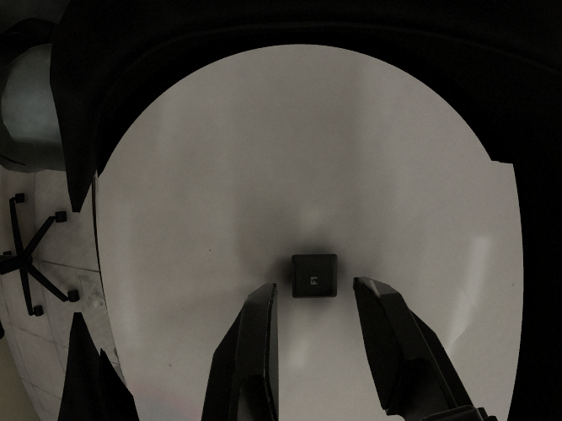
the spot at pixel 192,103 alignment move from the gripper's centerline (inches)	left by 2.0, up by 2.8
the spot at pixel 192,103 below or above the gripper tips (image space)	above
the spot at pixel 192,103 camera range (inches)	4.2
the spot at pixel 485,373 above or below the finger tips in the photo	below
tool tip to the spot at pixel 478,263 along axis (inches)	0.3
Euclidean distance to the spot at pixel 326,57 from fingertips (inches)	3.8
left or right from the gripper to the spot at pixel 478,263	right
